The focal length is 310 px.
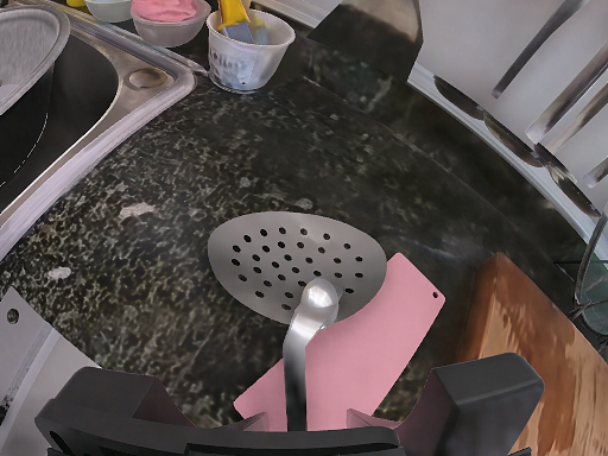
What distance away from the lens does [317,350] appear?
186 mm

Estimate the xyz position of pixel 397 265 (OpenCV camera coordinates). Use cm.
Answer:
(7.4, 3.0, 23.9)

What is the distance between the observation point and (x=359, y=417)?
10.9 centimetres

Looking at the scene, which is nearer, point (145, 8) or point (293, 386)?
point (293, 386)

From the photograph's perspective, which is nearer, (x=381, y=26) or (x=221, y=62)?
(x=381, y=26)

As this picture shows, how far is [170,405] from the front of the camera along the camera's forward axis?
5.0 centimetres

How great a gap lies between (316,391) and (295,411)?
0.04m

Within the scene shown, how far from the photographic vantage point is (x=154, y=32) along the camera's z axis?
25.3cm

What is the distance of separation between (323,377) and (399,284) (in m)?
0.09

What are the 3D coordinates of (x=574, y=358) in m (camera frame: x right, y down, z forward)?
(0.287, 0.138, 0.225)

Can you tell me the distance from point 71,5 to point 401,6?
448 mm

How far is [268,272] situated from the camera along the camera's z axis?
7.50 inches

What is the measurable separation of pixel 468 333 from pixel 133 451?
0.26 meters

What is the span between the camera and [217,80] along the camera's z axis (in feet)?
0.91

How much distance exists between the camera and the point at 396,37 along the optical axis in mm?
200

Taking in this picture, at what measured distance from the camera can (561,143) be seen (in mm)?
198

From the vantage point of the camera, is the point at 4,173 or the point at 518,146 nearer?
the point at 518,146

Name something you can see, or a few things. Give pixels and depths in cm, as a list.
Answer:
- spatula [397,42]: 20.2 cm
- hanging utensil [599,70]: 12.9 cm
- slotted steel skimmer [322,295]: 16.3 cm
- white patterned cup [228,64]: 25.0 cm
- small bowl [190,29]: 26.9 cm
